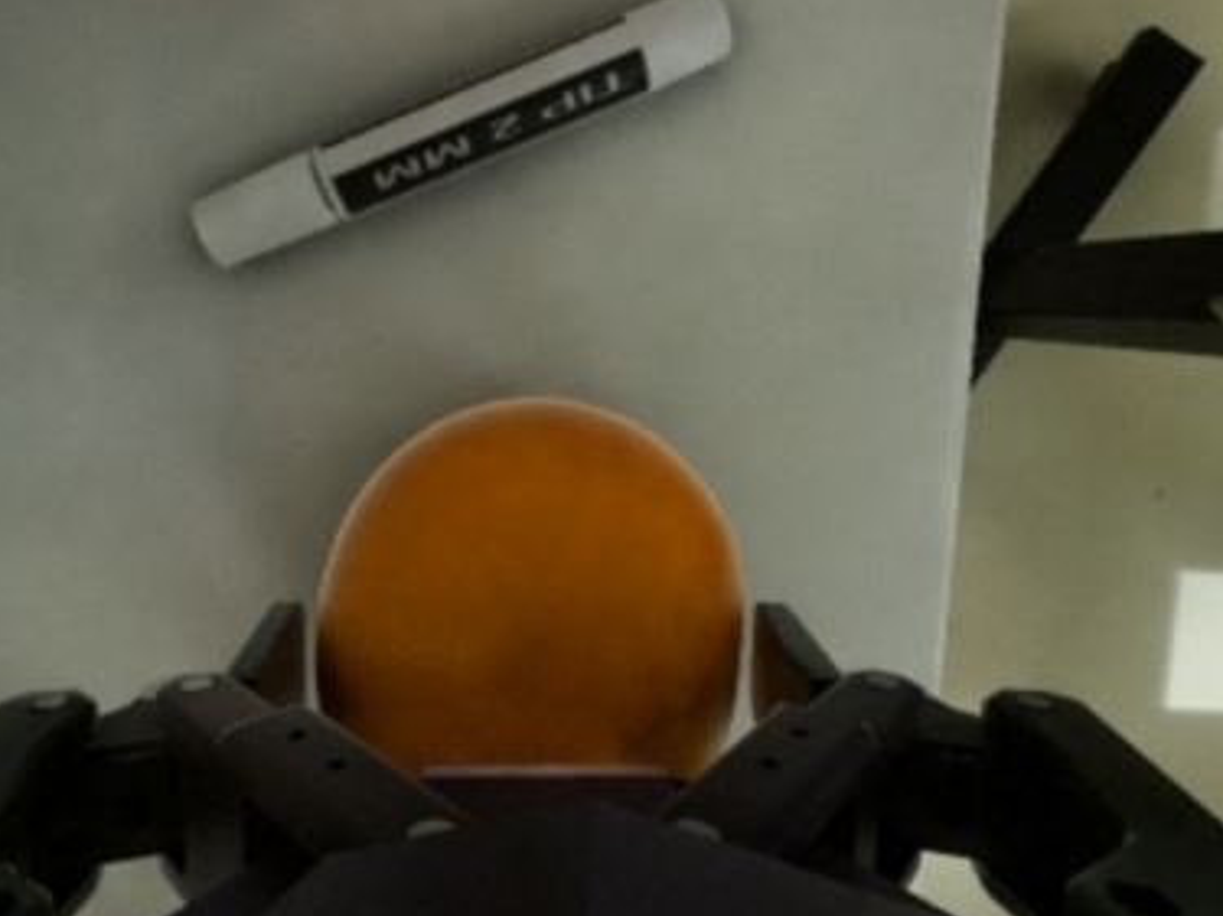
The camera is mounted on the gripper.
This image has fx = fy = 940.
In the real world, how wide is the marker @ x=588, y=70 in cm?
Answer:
1.7 cm
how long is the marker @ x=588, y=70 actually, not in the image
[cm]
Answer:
9.2 cm
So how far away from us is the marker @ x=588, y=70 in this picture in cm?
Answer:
19.4 cm
